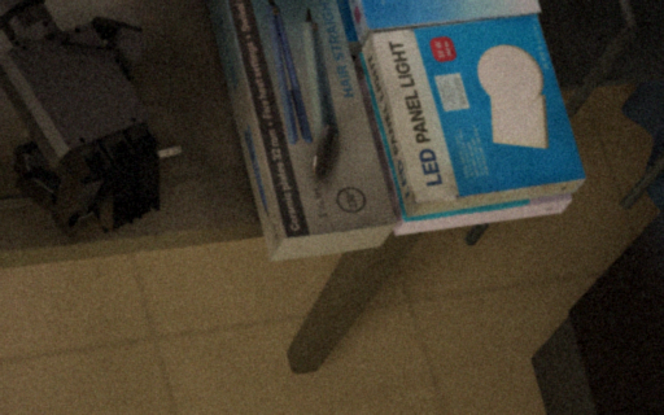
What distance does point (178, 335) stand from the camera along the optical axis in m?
2.723

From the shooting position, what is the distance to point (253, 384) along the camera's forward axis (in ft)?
8.928

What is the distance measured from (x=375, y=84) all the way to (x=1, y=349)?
781 millimetres

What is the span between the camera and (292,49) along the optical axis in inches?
80.97

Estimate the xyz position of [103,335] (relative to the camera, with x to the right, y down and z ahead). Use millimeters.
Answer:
(-276, 154, 2700)

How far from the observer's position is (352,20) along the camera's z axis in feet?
6.929

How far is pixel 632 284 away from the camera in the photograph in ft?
8.222

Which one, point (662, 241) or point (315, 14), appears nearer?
point (315, 14)

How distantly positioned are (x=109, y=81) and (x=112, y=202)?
0.107 m

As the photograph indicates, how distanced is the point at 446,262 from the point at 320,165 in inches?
34.20

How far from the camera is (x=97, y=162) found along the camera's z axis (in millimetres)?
1884

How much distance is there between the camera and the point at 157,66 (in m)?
2.080

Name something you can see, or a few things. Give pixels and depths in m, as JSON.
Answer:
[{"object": "grey hair straightener box", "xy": [310, 71], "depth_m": 2.052}]

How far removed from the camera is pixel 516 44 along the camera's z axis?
2104mm

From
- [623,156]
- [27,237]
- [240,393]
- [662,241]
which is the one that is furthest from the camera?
[623,156]

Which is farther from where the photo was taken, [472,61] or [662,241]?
[662,241]

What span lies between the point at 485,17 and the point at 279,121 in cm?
23.3

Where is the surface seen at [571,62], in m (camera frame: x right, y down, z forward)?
(0.264, -0.160, 2.475)
